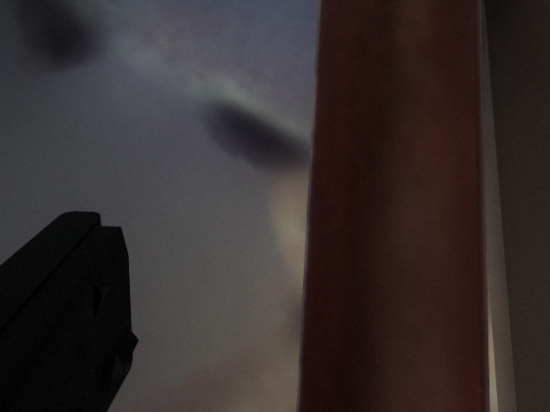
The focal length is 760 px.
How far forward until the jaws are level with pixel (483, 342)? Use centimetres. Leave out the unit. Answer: 0.7
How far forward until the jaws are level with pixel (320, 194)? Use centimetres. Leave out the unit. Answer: 1.3
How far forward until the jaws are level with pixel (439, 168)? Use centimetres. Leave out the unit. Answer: 1.2
